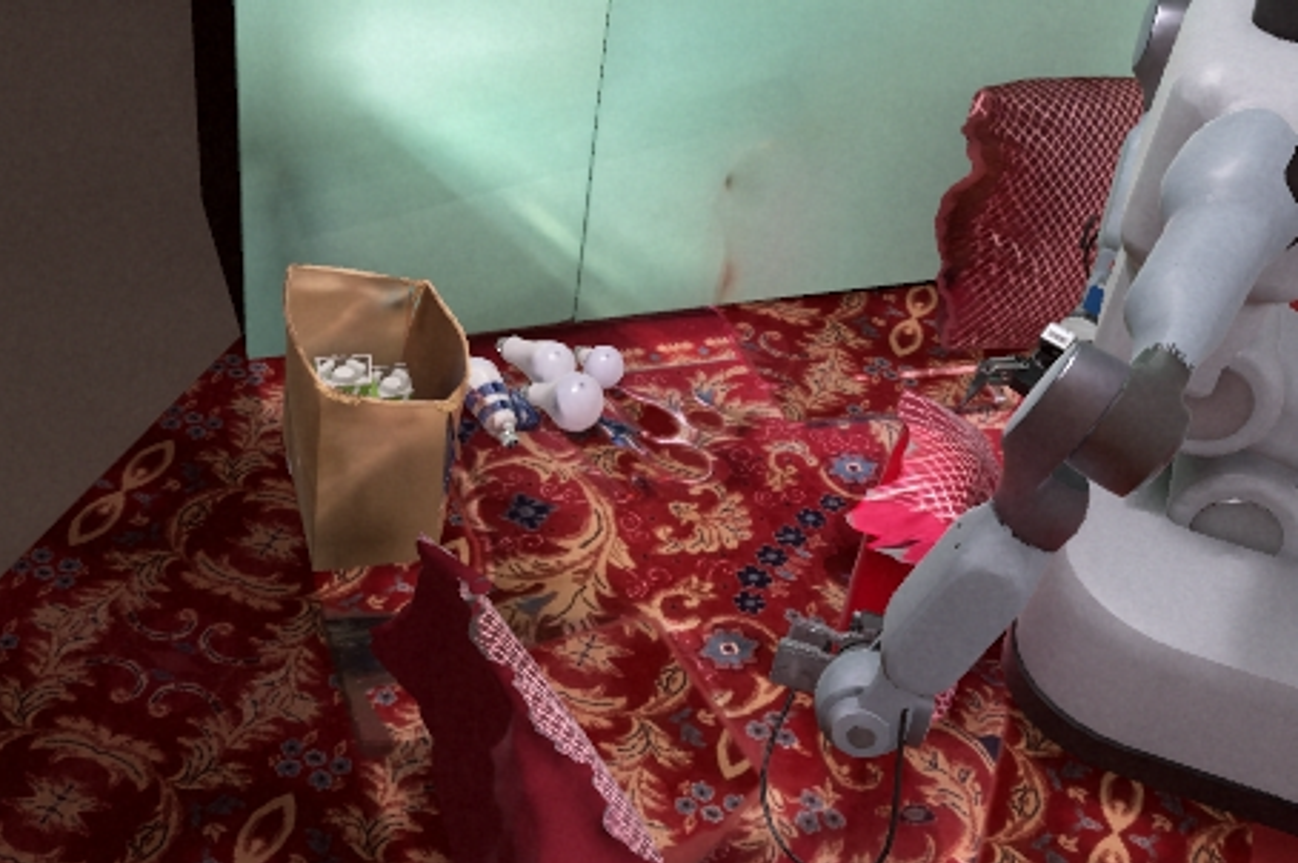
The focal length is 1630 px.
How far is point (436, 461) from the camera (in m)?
1.97
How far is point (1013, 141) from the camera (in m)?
2.38
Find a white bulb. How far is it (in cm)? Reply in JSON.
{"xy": [504, 410], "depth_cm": 226.0}
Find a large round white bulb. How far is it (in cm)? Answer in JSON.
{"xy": [564, 395], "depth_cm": 225.3}
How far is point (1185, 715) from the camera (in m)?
1.77
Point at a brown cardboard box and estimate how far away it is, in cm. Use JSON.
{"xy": [364, 518], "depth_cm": 200.5}
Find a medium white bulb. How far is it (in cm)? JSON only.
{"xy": [538, 355], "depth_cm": 232.9}
